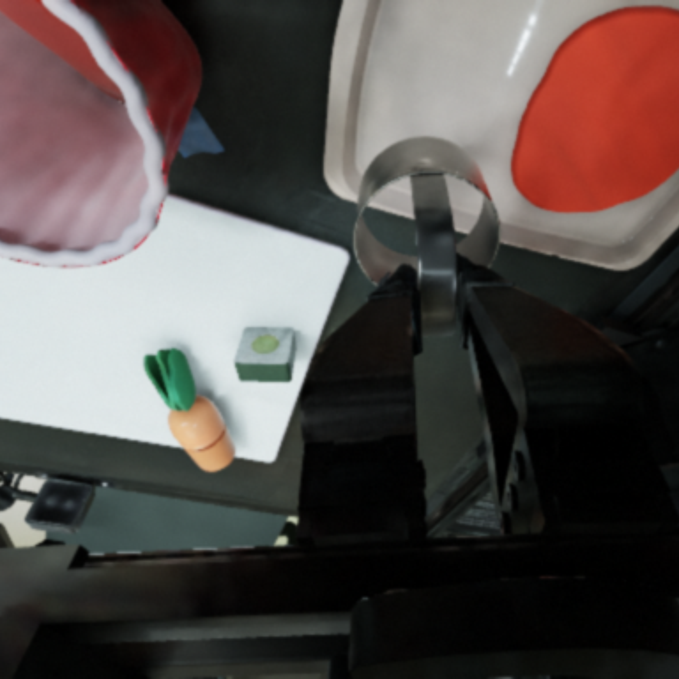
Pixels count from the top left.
fingertips → the red dough = 16 cm
